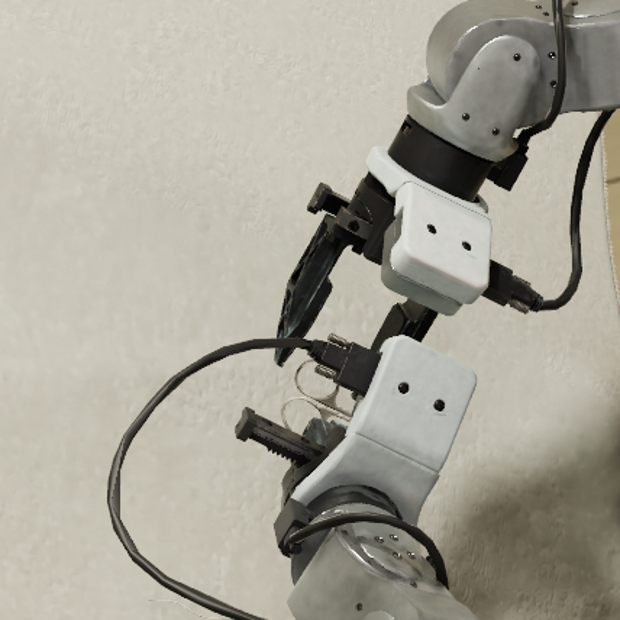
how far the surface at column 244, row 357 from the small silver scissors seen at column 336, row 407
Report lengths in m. 0.14 m
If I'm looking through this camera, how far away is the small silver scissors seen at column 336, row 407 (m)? 1.85 m
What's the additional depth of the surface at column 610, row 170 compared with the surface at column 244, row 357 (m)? 0.97 m
